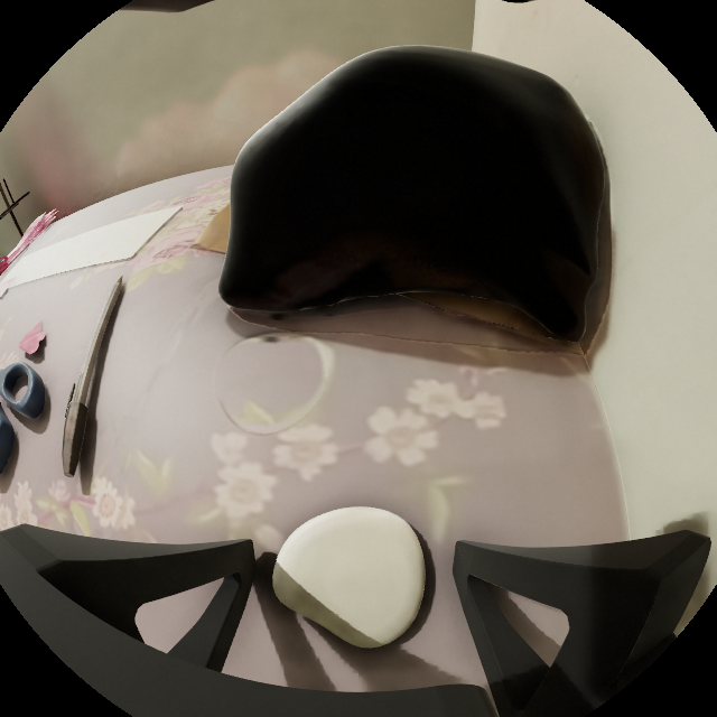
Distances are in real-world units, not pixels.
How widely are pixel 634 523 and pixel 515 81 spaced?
0.724 feet

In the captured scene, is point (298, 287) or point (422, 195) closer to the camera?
point (422, 195)

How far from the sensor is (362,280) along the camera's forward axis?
0.458ft

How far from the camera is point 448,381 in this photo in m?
0.130

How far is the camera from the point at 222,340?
14.4 centimetres

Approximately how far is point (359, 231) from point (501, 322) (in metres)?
0.092

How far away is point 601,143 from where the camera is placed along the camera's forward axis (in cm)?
9.5

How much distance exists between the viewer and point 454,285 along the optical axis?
0.144 meters

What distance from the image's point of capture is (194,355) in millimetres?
138

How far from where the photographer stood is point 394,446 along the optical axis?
111 millimetres

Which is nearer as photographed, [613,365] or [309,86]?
[613,365]

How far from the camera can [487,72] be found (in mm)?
80

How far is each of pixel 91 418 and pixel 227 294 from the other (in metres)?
0.109

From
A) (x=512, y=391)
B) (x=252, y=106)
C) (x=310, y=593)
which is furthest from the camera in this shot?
(x=252, y=106)

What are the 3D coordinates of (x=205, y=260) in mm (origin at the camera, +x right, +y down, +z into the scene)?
(-116, -75, 193)

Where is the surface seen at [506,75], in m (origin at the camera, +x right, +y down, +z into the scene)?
(0.073, -0.140, 0.082)

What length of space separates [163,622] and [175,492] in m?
0.058
